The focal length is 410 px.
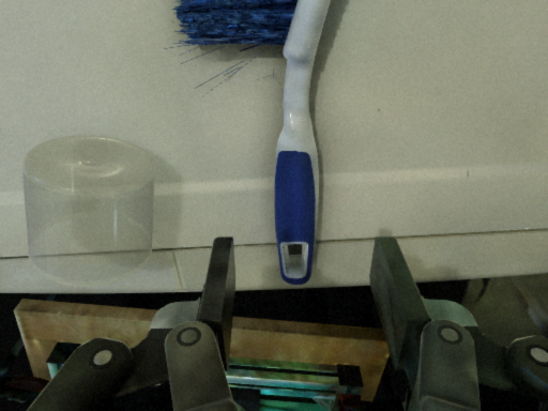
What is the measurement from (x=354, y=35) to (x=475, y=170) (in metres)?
0.111

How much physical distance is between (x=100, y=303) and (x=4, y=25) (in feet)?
5.596

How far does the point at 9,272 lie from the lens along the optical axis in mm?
287

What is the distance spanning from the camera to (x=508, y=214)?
0.263 meters

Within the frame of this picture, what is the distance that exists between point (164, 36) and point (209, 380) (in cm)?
17.6

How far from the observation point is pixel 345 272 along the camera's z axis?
0.948 feet

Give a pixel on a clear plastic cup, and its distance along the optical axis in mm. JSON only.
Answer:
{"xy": [76, 221], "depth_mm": 190}

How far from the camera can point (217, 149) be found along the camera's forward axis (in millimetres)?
240

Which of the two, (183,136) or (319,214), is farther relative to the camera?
(319,214)

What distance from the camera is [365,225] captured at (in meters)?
0.267

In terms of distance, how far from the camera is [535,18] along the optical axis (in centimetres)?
20.3

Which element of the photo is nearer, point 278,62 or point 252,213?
point 278,62

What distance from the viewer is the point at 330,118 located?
9.07 inches

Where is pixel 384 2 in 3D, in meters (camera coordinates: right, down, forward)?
(0.054, -0.098, 0.199)

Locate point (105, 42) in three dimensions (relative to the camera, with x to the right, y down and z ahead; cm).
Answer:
(-8.6, -8.3, 20.8)

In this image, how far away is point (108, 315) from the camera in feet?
2.161

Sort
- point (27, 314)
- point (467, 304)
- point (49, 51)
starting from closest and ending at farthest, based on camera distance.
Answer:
point (49, 51), point (27, 314), point (467, 304)

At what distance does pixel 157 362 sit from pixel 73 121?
17.9cm
